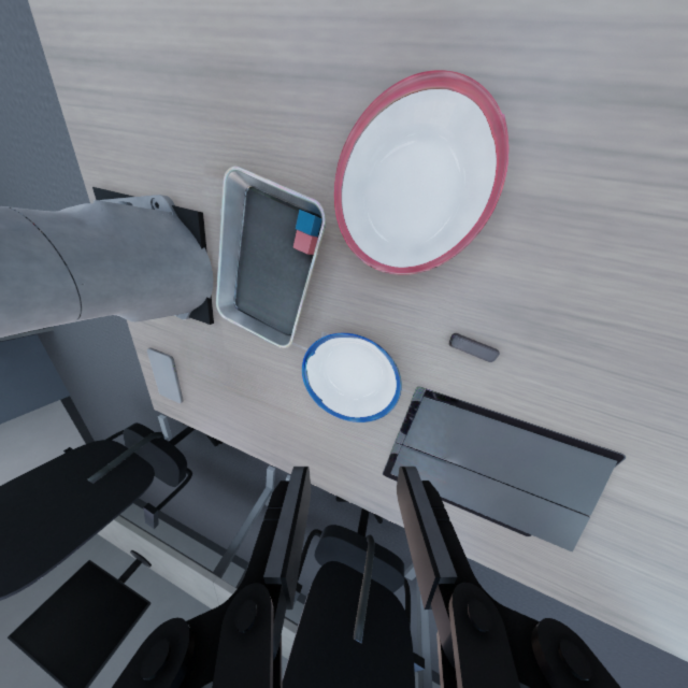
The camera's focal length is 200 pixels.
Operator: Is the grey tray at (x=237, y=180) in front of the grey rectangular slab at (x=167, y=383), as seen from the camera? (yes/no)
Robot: yes
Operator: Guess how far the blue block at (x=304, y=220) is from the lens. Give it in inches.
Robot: 8.9
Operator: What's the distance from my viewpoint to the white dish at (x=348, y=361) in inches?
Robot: 11.9
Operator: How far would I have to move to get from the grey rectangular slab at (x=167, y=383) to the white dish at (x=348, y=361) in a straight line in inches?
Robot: 17.9
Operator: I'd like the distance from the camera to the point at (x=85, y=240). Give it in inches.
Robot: 7.9
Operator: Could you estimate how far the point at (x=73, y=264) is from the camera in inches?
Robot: 7.5
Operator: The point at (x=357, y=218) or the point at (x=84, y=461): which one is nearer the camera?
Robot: point at (x=357, y=218)
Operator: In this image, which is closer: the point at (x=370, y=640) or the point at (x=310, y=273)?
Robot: point at (x=310, y=273)
